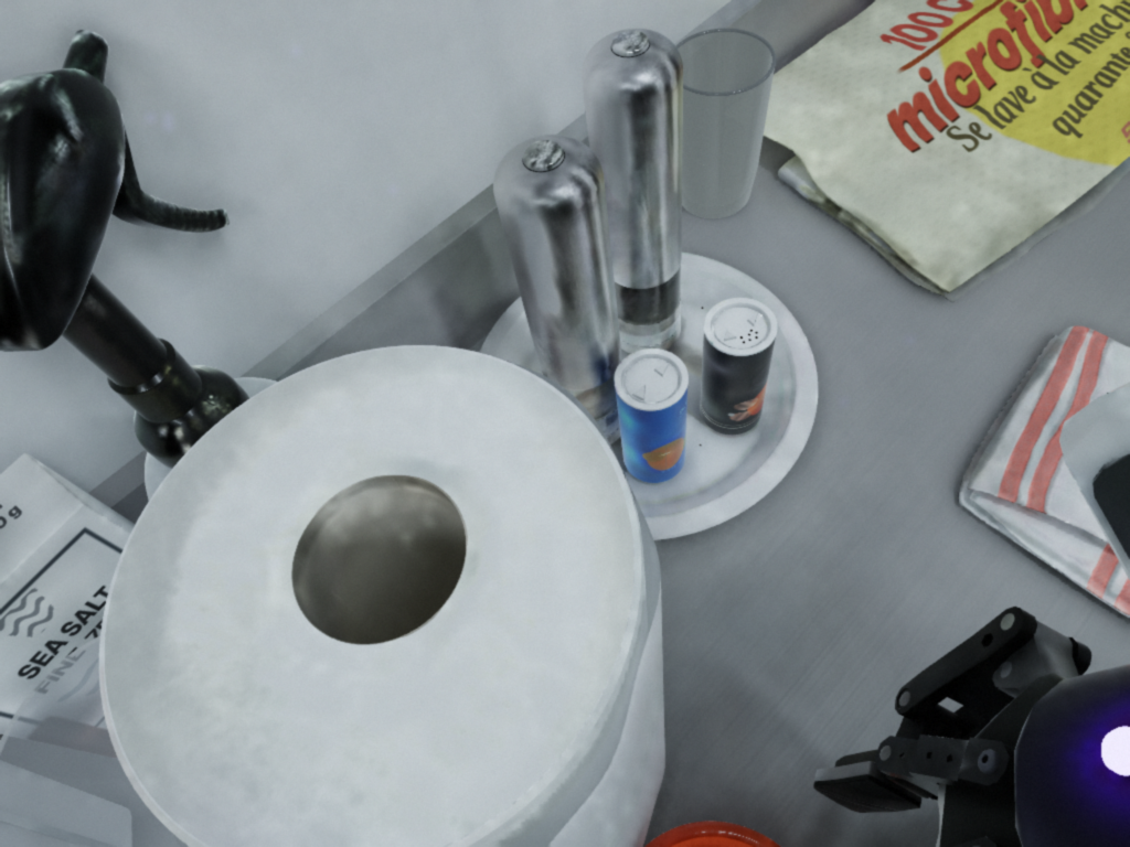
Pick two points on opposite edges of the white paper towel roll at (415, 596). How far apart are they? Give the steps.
Physical size ≈ 12.9 cm
Edges: (107, 596), (661, 596)
Size in the image = 661 - 107 = 554 px
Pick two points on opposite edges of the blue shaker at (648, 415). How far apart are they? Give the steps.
Physical size ≈ 3.8 cm
Edges: (617, 415), (686, 415)
Size in the image = 686 - 617 = 69 px
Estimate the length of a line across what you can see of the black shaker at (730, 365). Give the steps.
Physical size ≈ 3.9 cm
Edges: (701, 364), (770, 368)
Size in the image = √((770 - 701)² + (368 - 364)²) = 69 px
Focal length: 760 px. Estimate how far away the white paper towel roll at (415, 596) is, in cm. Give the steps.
Distance = focal length · physical size / size in the image = 760 · 12.9 / 554 = 17.7 cm
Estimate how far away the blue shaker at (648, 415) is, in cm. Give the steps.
Distance = focal length · physical size / size in the image = 760 · 3.8 / 69 = 41.9 cm
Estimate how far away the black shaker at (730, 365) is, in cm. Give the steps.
Distance = focal length · physical size / size in the image = 760 · 3.9 / 69 = 43.0 cm
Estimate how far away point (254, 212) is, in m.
0.389
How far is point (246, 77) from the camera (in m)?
0.347
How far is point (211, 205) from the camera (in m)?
0.370
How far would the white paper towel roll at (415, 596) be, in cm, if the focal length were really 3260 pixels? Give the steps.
Distance = focal length · physical size / size in the image = 3260 · 12.9 / 554 = 75.9 cm
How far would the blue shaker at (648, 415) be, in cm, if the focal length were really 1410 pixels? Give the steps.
Distance = focal length · physical size / size in the image = 1410 · 3.8 / 69 = 77.7 cm
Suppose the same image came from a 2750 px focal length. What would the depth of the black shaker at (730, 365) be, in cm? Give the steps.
Distance = focal length · physical size / size in the image = 2750 · 3.9 / 69 = 155.4 cm
